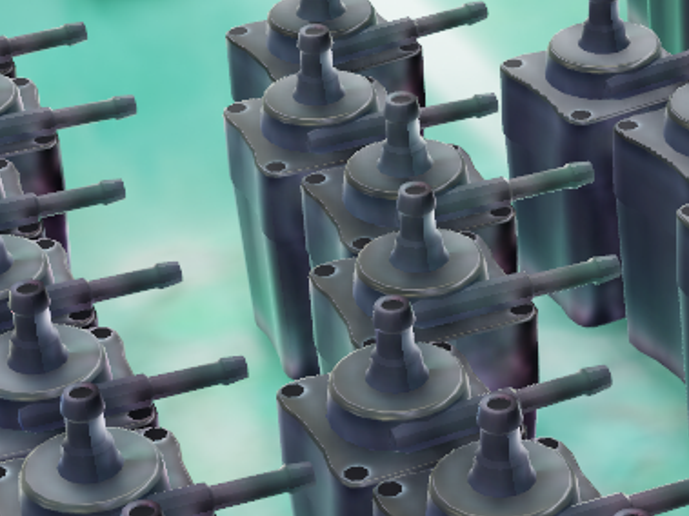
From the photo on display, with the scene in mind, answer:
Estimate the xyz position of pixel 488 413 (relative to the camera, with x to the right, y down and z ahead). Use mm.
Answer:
(27, 30, 504)

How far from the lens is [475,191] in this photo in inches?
24.41

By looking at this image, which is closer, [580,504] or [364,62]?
[580,504]

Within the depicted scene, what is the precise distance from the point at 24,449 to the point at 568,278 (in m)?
0.127

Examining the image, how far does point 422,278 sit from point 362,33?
0.131 metres

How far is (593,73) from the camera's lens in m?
0.665

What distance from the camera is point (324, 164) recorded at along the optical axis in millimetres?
648

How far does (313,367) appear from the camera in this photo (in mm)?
678

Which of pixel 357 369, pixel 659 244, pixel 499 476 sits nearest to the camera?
pixel 499 476

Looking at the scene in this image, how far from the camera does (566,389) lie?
21.62 inches

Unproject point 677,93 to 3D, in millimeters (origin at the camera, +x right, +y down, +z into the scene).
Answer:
(82, -40, 650)

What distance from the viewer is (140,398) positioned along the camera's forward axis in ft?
1.830

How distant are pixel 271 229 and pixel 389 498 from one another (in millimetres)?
142

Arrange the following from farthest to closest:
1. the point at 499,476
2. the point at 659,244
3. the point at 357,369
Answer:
1. the point at 659,244
2. the point at 357,369
3. the point at 499,476

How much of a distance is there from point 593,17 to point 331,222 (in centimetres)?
9.6

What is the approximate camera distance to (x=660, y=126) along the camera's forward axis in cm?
65.4

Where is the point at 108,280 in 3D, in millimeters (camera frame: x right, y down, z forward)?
(-53, 5, 597)

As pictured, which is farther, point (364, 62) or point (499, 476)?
point (364, 62)

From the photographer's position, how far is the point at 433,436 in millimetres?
539

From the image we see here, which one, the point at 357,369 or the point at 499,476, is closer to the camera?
the point at 499,476

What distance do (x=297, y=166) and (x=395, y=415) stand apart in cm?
12.5

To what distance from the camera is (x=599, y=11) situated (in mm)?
668

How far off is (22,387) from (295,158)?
12.3 cm
